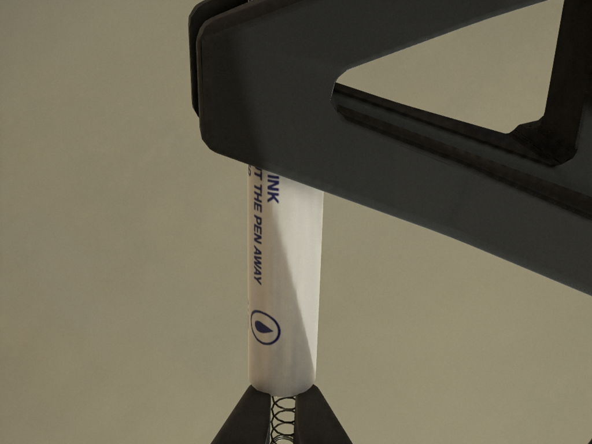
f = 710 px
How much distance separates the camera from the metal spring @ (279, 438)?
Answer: It's about 12 centimeters away.
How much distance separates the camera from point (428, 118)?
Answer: It's about 10 centimeters away.
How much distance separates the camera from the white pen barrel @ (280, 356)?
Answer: It's about 10 centimeters away.
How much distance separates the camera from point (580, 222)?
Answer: It's about 9 centimeters away.
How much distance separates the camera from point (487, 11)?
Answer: It's about 8 centimeters away.
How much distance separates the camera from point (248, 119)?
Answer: It's about 8 centimeters away.
